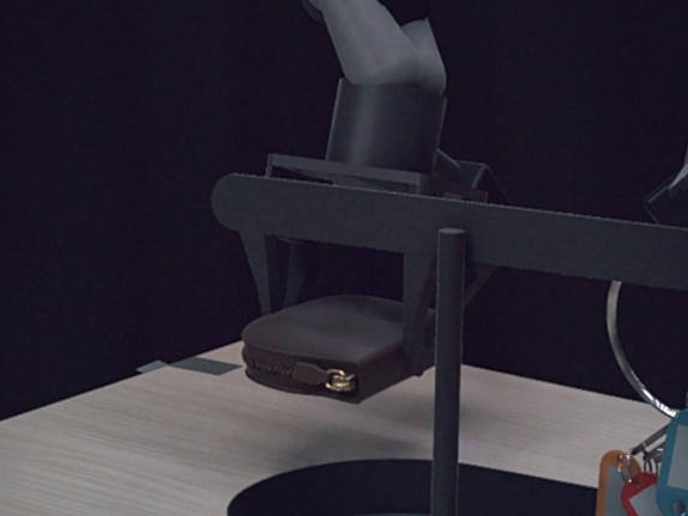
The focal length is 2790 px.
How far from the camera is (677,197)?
132.0 centimetres

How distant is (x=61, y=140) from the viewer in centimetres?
283.5

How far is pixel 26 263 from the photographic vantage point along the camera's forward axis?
2848mm

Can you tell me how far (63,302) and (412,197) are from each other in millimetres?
1709

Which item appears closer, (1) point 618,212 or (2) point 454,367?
(2) point 454,367

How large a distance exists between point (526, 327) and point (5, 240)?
1.909 feet

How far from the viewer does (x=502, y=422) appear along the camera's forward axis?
5.013 feet

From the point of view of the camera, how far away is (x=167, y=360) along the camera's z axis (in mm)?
2996

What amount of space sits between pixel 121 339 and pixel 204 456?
1.452 metres

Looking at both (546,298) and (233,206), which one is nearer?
(233,206)

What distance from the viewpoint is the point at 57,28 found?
280.8cm

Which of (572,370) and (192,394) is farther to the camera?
(572,370)

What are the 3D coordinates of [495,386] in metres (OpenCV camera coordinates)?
(0.086, 0.073, 1.593)

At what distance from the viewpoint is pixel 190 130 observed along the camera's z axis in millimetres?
2936

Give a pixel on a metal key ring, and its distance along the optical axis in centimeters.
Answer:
[683, 465], 117.1 centimeters

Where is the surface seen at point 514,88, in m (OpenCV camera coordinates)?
(0.180, -0.178, 2.944)

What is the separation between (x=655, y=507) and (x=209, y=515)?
0.286 metres

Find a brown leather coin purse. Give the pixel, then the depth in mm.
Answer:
(342, 358), 1400 mm

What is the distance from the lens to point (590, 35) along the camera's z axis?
2.902 metres

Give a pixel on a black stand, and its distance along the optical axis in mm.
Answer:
(409, 483), 1379 mm
